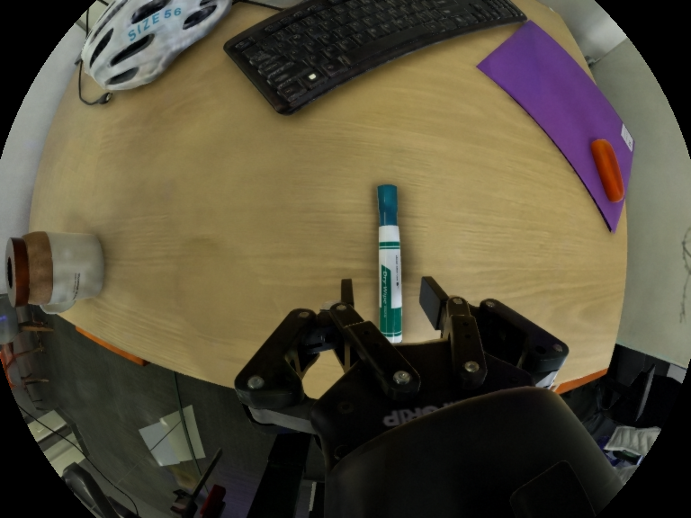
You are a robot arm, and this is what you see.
### So how far away from us is the purple folder located at (515, 66) in this picture?
20 cm

### At what distance from the camera does point (444, 193) appear?
20 cm

### So how far is the green marker located at (390, 256) from the purple folder located at (515, 66)?
31 cm

### the camera and point (492, 248) more than 34 cm apart?
nope

### How far into the scene is point (167, 209), counting from the camera?
21 cm

